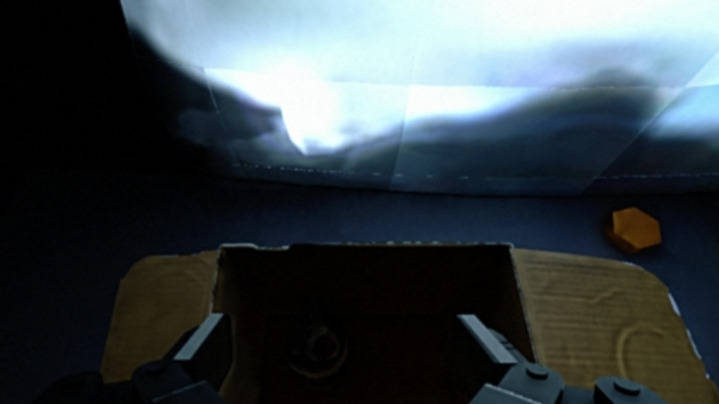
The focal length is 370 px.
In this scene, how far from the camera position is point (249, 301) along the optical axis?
0.29 m

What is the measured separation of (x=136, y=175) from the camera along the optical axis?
0.45m

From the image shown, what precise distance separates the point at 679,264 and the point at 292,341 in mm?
417

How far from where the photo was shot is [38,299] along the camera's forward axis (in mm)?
355

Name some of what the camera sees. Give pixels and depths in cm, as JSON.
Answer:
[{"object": "hexagon", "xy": [619, 231], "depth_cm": 42.9}]

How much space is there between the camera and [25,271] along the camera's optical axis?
0.37m

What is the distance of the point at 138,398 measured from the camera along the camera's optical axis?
0.08 metres

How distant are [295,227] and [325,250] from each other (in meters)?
0.19

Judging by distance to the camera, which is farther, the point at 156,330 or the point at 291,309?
the point at 291,309

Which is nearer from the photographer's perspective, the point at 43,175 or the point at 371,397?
the point at 371,397

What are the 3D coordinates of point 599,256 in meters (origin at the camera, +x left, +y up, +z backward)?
(-0.253, -0.064, -0.428)

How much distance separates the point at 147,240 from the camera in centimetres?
40.1

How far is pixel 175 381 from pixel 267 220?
34.5 centimetres

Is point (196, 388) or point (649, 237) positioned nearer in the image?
point (196, 388)

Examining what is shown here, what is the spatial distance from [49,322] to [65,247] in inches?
3.45

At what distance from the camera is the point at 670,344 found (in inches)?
9.05

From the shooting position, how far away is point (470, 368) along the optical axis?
0.403 ft

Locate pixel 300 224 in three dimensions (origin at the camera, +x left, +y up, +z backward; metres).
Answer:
(0.073, -0.030, -0.425)
